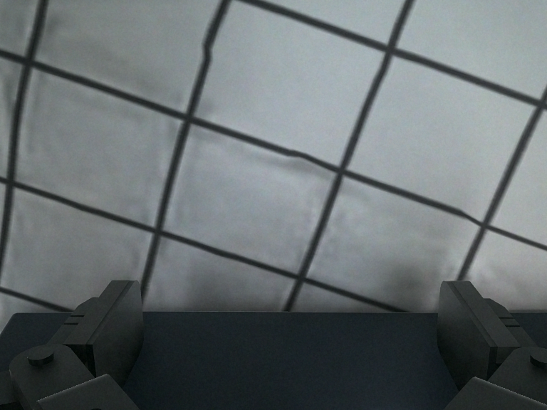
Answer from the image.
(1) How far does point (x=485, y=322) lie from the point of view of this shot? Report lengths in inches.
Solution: The depth is 4.8 inches.
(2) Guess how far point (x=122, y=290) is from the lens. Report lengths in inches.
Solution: It's about 5.5 inches away.
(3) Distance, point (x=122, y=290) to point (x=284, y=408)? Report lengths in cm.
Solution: 5.2 centimeters
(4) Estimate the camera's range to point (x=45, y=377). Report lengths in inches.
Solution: Point (x=45, y=377) sits about 4.0 inches away.
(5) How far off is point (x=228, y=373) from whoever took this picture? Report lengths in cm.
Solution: Point (x=228, y=373) sits about 14.4 centimeters away.
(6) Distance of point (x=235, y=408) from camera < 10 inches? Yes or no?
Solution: Yes
